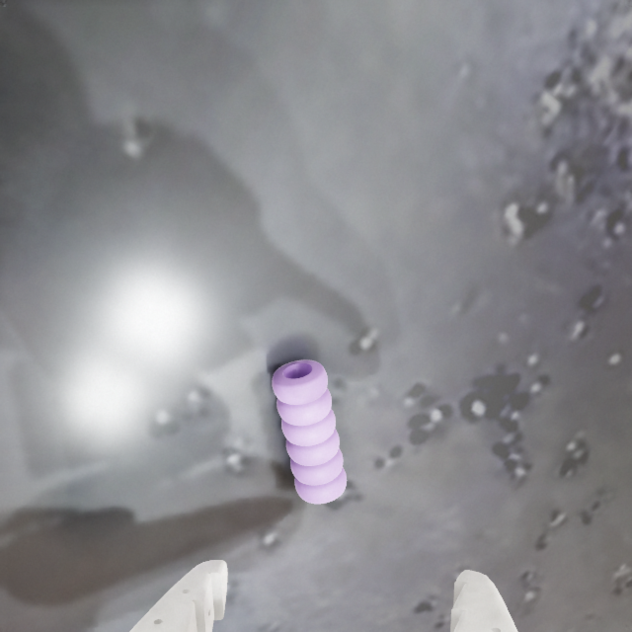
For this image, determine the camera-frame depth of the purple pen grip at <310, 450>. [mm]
186

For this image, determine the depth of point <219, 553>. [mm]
208

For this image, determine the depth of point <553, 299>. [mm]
209

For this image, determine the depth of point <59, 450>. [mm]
182

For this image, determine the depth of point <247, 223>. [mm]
175

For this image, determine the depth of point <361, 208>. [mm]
182

